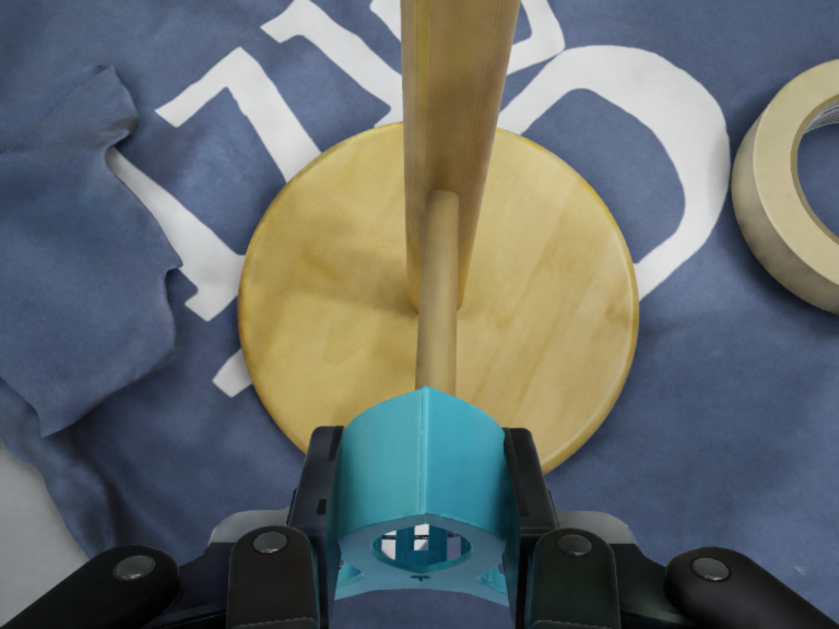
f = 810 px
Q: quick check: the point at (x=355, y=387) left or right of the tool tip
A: left
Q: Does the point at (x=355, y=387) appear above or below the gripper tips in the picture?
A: Above
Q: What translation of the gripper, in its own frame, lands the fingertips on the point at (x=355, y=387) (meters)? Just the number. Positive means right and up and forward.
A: -0.026, -0.046, 0.143
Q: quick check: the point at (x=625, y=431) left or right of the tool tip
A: right
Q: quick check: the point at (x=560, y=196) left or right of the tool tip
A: right
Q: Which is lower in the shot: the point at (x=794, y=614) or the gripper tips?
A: The point at (x=794, y=614)
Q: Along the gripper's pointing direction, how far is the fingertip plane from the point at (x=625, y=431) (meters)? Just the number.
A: 0.146
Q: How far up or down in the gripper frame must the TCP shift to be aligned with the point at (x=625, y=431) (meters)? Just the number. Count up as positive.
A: -0.067
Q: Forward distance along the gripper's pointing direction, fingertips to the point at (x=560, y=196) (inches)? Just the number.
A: 7.5
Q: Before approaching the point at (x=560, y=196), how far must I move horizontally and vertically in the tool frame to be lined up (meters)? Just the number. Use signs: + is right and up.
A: 0.059, 0.020
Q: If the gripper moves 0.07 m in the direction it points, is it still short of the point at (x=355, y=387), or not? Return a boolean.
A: True
